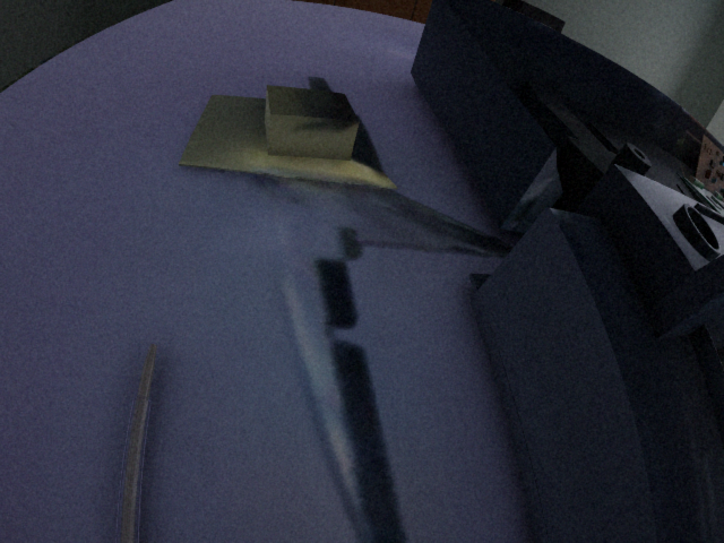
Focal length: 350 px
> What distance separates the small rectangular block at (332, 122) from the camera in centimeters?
14.2
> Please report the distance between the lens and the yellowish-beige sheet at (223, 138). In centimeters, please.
15.6
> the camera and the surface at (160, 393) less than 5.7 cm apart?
No
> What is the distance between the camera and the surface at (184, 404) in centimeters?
8.0
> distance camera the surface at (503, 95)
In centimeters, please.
13.8
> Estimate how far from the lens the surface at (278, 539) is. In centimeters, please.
6.5
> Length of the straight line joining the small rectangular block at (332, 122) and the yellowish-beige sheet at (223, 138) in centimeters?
5.7
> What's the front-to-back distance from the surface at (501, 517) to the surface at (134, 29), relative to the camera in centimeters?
21.3
